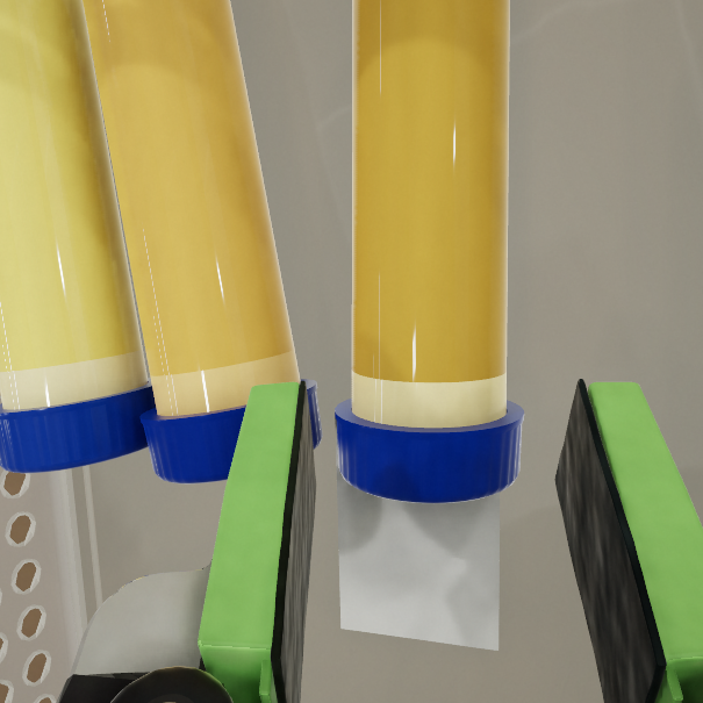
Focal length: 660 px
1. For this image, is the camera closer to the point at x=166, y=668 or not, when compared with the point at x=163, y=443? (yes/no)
Yes
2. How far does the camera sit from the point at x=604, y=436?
3.1 inches
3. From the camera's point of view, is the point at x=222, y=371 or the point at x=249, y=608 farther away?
The point at x=222, y=371
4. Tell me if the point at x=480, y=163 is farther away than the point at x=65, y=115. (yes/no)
No
